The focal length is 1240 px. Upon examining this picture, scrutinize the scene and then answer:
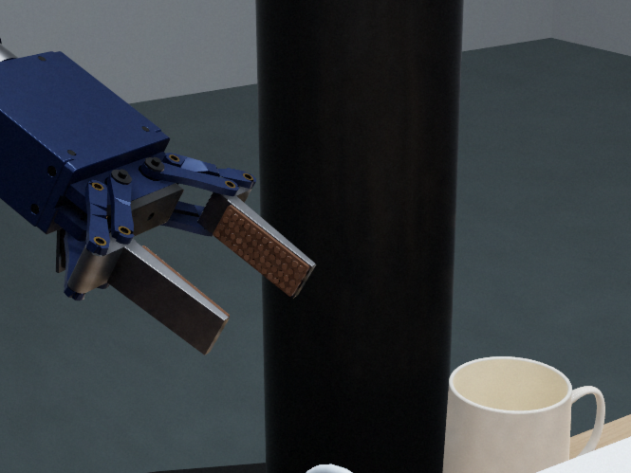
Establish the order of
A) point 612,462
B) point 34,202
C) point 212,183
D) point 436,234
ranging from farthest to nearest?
point 436,234 > point 212,183 > point 34,202 > point 612,462

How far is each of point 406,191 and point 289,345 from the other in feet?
0.529

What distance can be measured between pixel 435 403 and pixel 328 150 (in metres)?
0.242

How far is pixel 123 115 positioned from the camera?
63.3cm

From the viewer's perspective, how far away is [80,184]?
1.901 feet

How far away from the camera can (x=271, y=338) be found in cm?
100.6

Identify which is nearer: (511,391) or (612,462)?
(612,462)

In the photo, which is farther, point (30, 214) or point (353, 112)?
point (353, 112)

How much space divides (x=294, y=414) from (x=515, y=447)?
27.9 cm

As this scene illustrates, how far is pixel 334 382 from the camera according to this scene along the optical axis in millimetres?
975

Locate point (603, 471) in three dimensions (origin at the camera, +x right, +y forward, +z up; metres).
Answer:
(0.112, 0.483, -0.092)

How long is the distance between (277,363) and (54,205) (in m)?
0.451

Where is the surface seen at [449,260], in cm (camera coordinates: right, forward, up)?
(10.6, 98.5, -1.9)

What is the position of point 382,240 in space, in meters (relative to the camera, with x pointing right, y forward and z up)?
(0.051, 0.932, -0.003)

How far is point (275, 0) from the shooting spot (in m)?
0.897

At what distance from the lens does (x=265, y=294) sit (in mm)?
1006

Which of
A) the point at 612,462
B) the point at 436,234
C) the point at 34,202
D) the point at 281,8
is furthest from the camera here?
the point at 436,234

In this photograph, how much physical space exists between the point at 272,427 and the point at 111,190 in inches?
19.45

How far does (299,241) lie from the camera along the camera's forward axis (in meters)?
0.947

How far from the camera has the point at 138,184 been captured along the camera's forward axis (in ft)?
1.981

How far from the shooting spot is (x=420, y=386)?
992 millimetres

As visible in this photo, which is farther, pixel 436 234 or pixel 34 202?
pixel 436 234

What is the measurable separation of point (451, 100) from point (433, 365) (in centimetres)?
21.7
